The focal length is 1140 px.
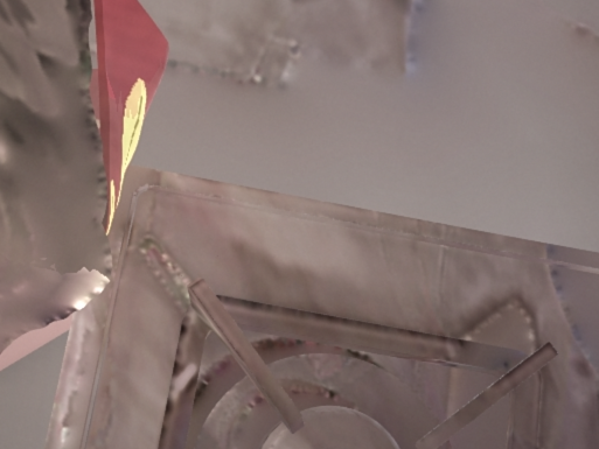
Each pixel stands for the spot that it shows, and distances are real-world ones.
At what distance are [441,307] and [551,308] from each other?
6.0cm

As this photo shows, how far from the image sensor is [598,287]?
0.62m

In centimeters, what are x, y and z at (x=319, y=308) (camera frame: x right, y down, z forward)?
(1.0, 4.3, 59.0)

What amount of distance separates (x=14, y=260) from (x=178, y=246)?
0.14 m

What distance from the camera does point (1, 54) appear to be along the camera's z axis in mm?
483

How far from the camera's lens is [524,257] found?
24.30 inches

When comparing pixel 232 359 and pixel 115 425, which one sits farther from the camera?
pixel 232 359

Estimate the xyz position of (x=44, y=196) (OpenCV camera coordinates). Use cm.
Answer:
(-10.2, -1.1, 45.7)

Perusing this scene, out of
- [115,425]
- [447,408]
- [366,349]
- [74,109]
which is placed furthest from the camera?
[447,408]

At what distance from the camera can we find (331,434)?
579mm

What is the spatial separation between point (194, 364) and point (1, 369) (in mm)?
179

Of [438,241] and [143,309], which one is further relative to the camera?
[438,241]

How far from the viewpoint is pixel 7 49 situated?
1.589 feet

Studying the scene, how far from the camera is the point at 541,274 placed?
0.62m

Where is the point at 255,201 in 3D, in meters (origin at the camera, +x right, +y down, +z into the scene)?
(-0.023, -0.012, 0.605)

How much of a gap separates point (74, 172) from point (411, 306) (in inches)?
8.43

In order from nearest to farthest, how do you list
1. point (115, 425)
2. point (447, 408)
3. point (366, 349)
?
1. point (115, 425)
2. point (366, 349)
3. point (447, 408)

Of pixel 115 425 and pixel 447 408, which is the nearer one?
pixel 115 425

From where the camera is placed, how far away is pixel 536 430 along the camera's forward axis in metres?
0.59

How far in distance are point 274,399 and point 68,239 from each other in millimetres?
144

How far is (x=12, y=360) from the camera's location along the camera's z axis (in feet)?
2.27

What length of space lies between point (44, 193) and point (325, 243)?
7.37 inches

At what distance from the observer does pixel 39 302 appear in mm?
472
